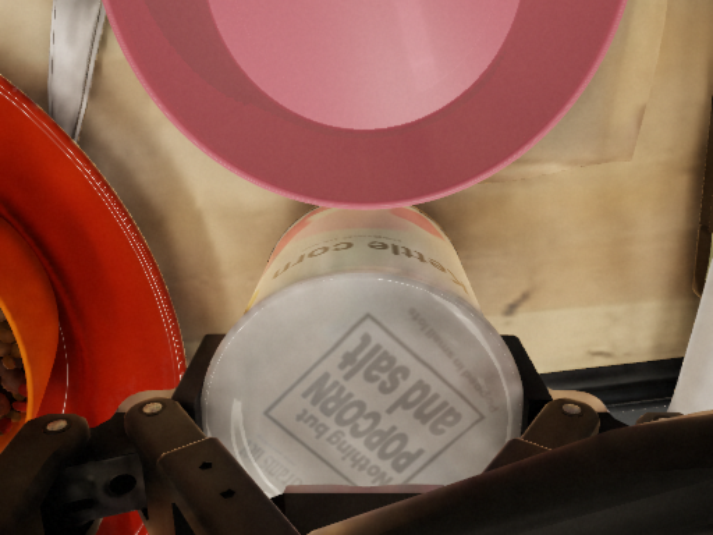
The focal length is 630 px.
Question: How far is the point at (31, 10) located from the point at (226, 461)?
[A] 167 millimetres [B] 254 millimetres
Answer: A

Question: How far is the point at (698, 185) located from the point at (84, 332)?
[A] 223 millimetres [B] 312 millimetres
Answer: A

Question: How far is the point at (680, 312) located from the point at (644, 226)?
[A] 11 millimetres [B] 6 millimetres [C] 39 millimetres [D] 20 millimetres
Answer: C

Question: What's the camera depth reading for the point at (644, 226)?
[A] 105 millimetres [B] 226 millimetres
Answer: B

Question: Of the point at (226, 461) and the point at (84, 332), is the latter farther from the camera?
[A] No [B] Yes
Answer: B

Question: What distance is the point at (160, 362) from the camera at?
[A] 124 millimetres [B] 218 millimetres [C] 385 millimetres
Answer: B

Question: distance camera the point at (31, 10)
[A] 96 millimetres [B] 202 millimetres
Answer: B

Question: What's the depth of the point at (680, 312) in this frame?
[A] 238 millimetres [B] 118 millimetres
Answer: A

